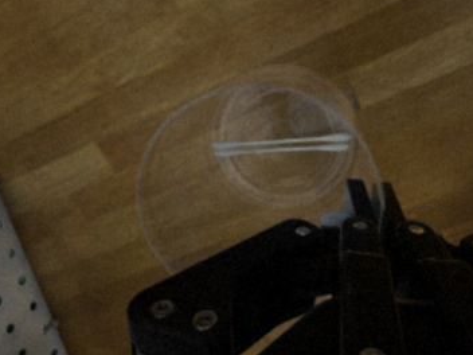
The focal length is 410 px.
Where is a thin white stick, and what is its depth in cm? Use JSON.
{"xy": [227, 144], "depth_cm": 23.2}
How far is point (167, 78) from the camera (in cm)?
27.5
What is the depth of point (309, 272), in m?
0.123
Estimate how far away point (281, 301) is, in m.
0.126
